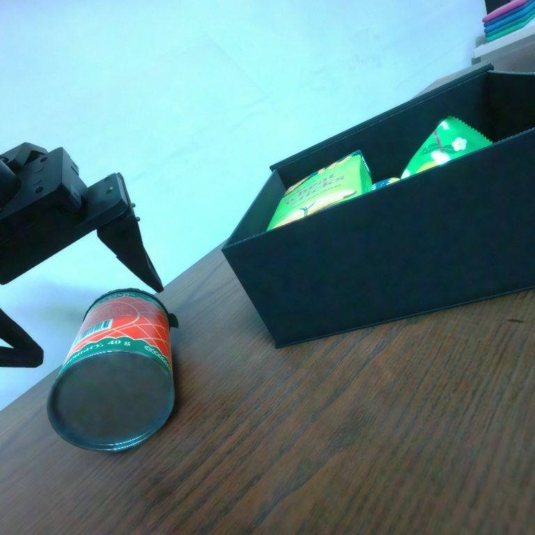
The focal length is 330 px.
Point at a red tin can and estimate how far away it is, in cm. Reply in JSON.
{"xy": [100, 392], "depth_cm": 18.9}
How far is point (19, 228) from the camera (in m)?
0.149
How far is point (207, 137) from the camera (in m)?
0.515
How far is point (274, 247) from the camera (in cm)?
18.2
